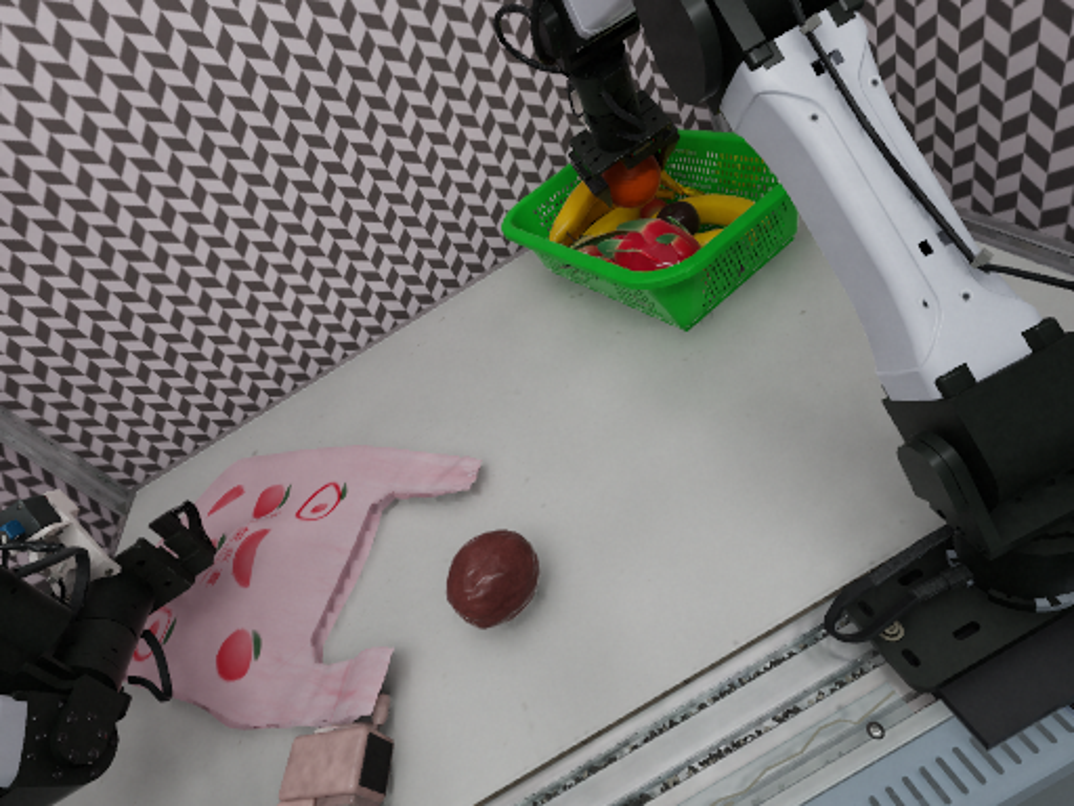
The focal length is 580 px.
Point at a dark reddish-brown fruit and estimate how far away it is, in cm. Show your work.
Pixel: (477, 580)
Endpoints: (457, 613), (529, 541)
Size in the image = √((529 - 457)² + (613 - 541)²) = 102 px
Physical size ≈ 8.0 cm
Depth = focal length × physical size / size in the image = 580 × 8.0 / 102 = 45.5 cm
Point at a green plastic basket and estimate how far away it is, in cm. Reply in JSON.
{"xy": [672, 292], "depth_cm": 59.6}
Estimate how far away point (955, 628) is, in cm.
33.8
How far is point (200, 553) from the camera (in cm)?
54.0
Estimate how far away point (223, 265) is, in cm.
85.0
